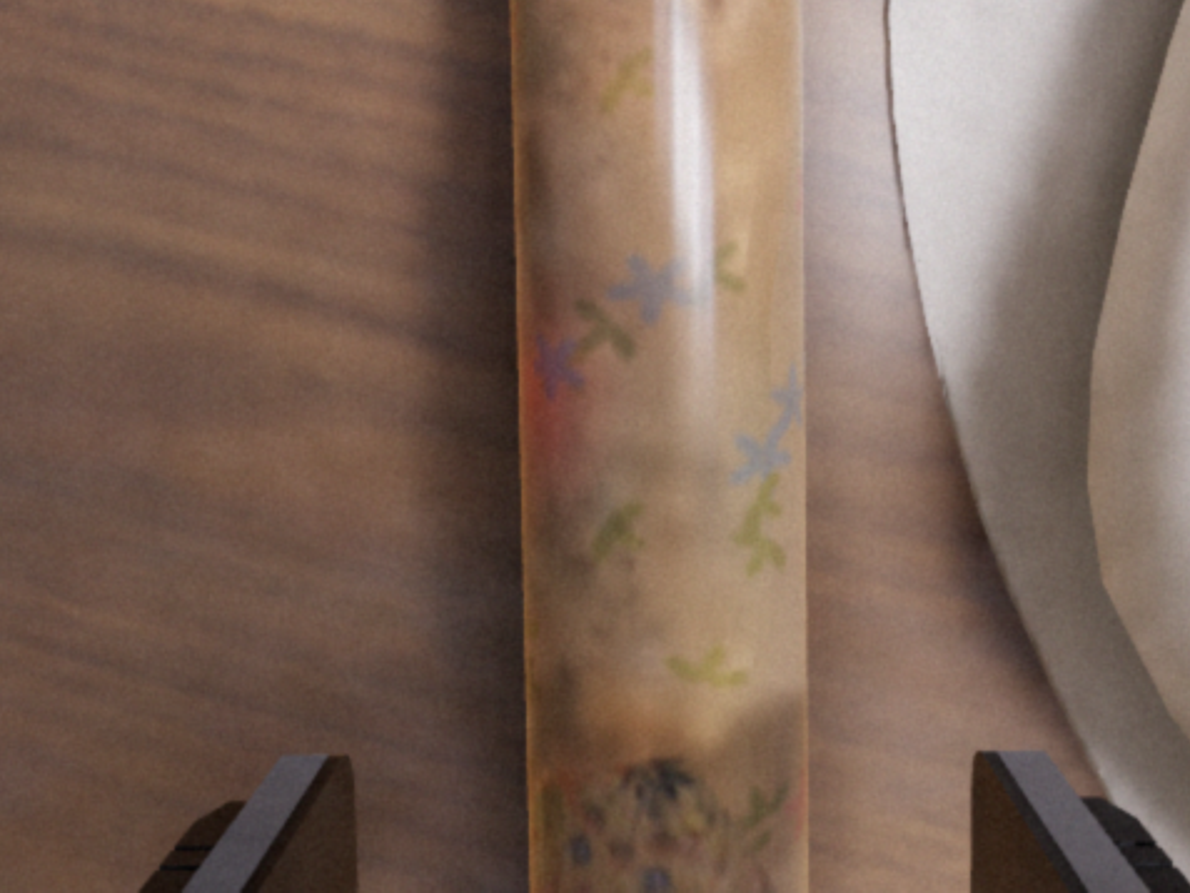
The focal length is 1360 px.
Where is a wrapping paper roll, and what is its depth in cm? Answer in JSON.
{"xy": [692, 427], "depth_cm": 16.3}
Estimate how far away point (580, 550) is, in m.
0.168
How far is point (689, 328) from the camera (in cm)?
16.3
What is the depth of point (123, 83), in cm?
20.0
